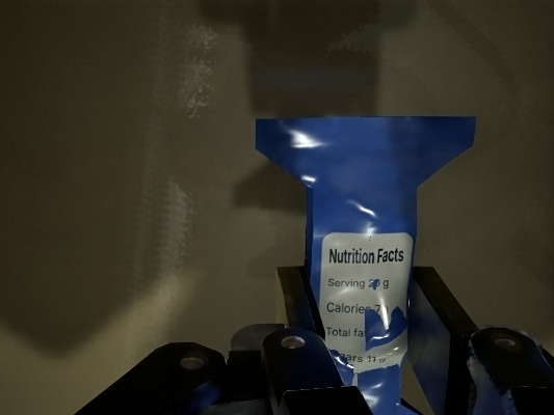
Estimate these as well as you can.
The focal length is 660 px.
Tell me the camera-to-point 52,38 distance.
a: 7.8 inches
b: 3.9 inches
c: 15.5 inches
a
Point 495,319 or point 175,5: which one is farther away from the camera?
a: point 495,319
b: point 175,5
a
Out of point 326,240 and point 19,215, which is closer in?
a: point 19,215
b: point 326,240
b
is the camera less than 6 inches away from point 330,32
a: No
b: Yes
a
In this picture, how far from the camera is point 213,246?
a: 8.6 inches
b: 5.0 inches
a
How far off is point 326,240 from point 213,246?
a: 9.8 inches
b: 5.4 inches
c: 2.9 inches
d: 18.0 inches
c
